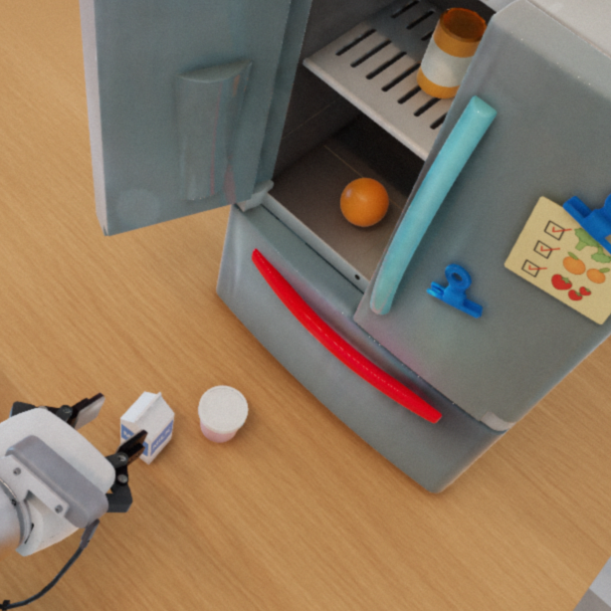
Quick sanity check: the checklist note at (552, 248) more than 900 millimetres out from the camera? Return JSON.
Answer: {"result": false}
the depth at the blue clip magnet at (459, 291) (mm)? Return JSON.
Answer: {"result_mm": 689}
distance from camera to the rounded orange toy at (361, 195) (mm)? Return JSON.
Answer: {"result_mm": 836}
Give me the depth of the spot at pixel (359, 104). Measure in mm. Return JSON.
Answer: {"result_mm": 732}
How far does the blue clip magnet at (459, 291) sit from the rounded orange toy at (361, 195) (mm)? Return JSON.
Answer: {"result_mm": 191}
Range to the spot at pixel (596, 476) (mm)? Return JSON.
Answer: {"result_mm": 1025}
